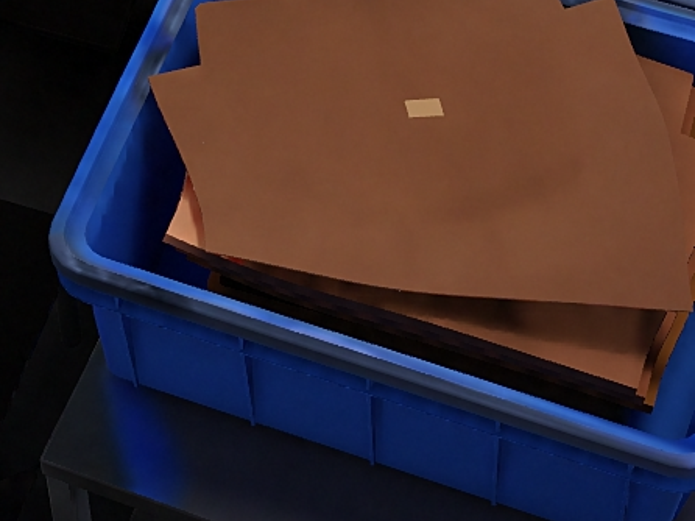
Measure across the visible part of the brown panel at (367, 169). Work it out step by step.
True size ≈ 35.3 cm
Edges: (196, 198), (664, 121)
Size in pixels = √((664 − 196)² + (198 − 121)²) = 474 px
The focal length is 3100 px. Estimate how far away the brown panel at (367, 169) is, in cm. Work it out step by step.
Distance = focal length × true size / size in pixels = 3100 × 35.3 / 474 = 230.9 cm
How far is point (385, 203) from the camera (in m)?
2.295
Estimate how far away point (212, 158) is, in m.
2.312
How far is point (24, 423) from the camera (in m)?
2.977
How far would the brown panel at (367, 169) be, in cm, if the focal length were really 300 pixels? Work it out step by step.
Distance = focal length × true size / size in pixels = 300 × 35.3 / 474 = 22.3 cm
